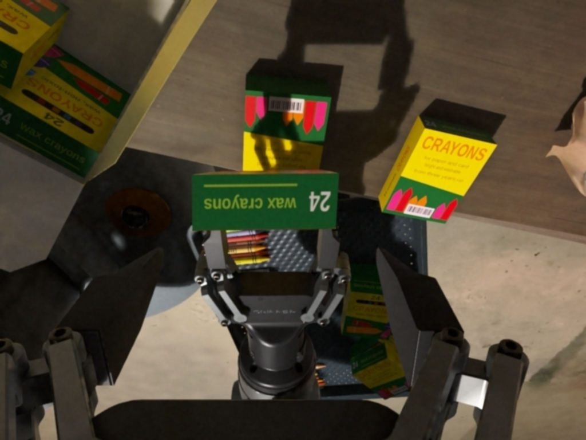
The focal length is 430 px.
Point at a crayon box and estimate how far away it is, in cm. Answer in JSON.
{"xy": [290, 203], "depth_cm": 20.4}
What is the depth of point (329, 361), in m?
0.77
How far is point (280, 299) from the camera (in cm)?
33.0
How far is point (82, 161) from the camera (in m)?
0.30
